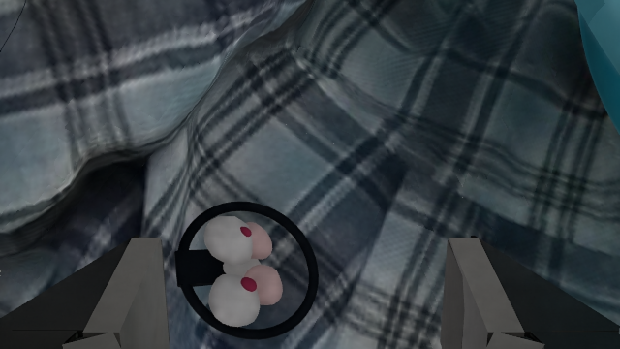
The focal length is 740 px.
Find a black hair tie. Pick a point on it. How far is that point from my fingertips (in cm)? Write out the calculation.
Where the fingertips would meet: pixel (305, 282), depth ≈ 16.5 cm
Black hair tie: pixel (237, 301), depth ≈ 23.4 cm
Forward = object depth - fingertip depth = 23.4 - 16.5 = 6.9 cm
Right of the fingertips ≈ -2.2 cm
Down from the fingertips ≈ 1.6 cm
Straight-line distance = √(forward² + right² + down²) = √(6.9² + (-2.2)² + 1.6²) = 7.4 cm
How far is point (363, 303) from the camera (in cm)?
24.6
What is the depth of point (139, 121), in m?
0.186
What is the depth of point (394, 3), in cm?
30.7
